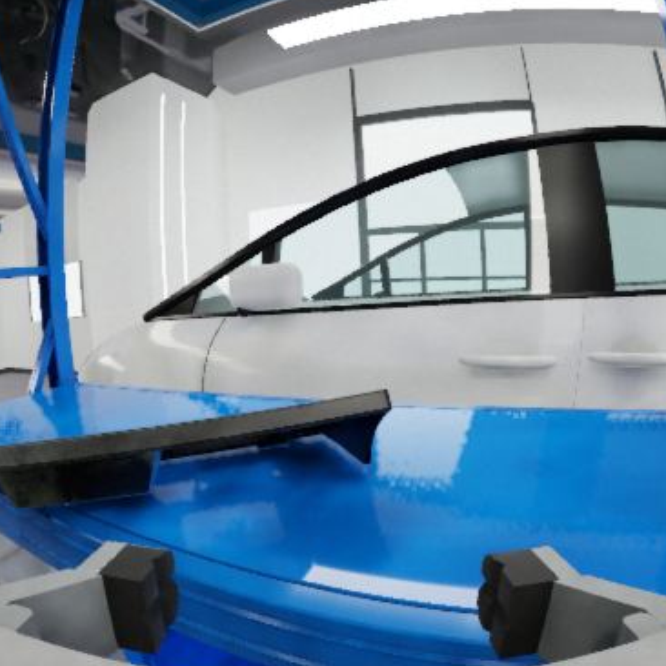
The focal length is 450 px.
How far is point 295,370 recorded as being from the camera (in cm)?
116.0

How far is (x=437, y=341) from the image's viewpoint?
104.2 centimetres

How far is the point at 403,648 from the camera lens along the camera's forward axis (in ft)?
0.577

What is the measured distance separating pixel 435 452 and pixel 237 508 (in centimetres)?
19.5

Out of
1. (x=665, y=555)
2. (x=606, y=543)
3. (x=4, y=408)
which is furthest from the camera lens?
(x=4, y=408)

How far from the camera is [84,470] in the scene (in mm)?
281

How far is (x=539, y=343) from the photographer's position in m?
0.942

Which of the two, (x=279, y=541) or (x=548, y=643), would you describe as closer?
(x=548, y=643)

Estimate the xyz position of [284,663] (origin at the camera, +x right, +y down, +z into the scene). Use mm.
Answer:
(-28, 188, 204)

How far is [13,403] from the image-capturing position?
2.205ft

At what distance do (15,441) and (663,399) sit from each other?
1.194 metres

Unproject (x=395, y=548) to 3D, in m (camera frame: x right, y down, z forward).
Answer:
(0.038, 0.131, 0.247)

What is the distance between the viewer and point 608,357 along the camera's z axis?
2.748 feet

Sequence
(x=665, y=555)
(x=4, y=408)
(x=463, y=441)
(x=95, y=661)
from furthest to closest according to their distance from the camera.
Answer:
(x=4, y=408) → (x=463, y=441) → (x=665, y=555) → (x=95, y=661)

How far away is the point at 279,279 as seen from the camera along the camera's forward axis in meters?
1.173

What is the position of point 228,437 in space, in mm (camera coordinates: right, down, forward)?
(-68, 67, 278)

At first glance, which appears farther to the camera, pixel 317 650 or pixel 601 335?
pixel 601 335

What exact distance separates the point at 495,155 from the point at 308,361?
76.8 centimetres

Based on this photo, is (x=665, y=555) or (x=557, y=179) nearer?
(x=665, y=555)

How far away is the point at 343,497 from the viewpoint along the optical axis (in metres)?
0.322

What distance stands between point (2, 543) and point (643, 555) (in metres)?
0.951

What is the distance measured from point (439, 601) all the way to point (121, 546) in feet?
0.582

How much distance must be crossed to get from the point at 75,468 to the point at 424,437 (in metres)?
0.331
